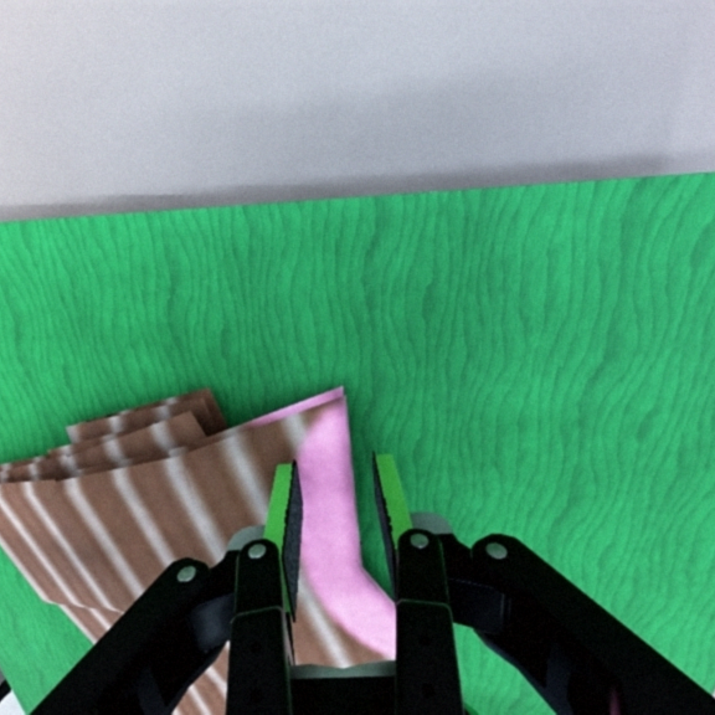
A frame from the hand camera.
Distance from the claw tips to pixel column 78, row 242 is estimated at 0.141 meters.
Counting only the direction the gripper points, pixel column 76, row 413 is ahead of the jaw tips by 0.038 meters.
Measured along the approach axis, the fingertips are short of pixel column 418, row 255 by 0.012 meters.
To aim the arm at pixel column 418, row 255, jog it 0.027 meters right and 0.087 meters up.
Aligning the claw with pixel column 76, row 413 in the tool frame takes 0.125 meters left and 0.009 meters up.
